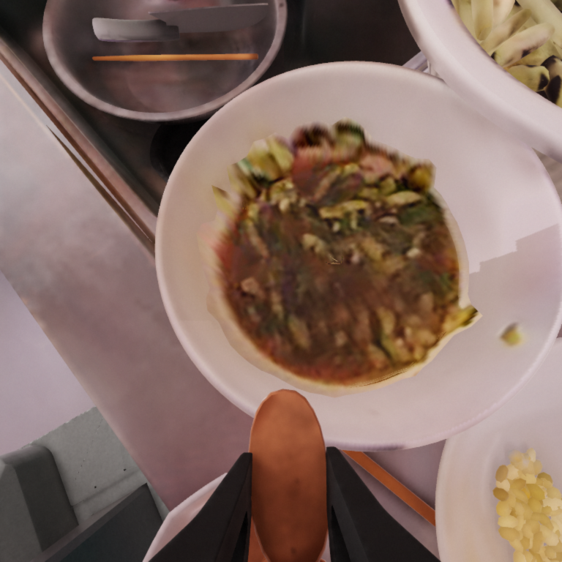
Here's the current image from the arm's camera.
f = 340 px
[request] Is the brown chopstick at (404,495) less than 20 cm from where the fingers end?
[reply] Yes
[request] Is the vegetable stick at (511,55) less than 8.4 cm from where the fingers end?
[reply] No
